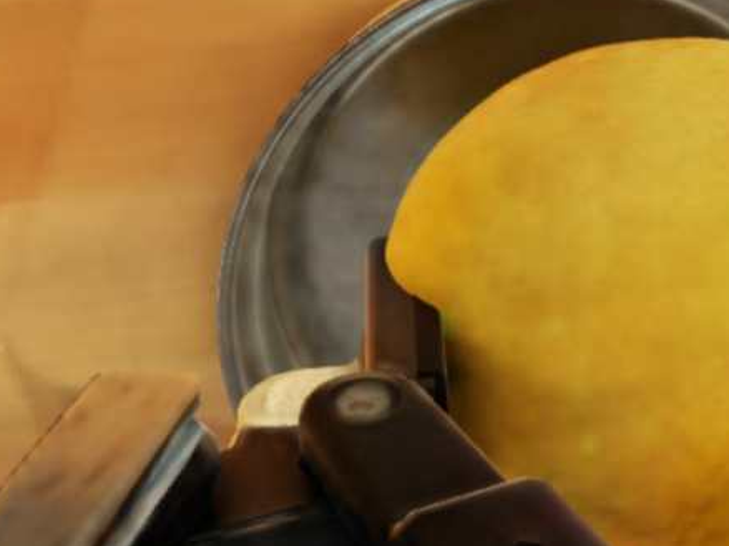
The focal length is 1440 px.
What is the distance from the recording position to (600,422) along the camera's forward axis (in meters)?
0.133

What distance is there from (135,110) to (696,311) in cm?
10.5

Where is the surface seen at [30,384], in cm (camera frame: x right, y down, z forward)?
(-5.2, 1.7, 22.8)

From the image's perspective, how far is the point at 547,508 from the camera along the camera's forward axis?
0.327 feet

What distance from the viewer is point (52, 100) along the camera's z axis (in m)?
0.209

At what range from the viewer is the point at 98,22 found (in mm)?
204

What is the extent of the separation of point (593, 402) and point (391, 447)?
0.026m

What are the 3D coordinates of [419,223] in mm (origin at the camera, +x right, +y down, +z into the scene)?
(6, -5, 150)

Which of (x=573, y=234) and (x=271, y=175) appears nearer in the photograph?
(x=573, y=234)

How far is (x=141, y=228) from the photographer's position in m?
0.217

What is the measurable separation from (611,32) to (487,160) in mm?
67

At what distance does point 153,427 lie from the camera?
113mm

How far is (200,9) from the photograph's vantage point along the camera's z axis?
20.3cm

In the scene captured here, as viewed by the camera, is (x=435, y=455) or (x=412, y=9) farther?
(x=412, y=9)

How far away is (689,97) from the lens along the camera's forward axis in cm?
14.3

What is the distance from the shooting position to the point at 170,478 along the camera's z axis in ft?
0.366

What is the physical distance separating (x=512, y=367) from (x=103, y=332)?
0.336ft

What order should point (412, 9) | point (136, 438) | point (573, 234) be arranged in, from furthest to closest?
point (412, 9), point (573, 234), point (136, 438)

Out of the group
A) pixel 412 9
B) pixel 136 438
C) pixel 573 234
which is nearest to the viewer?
pixel 136 438

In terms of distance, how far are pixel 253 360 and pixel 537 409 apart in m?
0.069

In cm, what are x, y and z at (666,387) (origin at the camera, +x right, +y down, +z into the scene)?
(2.7, 1.0, 13.1)

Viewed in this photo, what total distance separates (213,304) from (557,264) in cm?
9.6
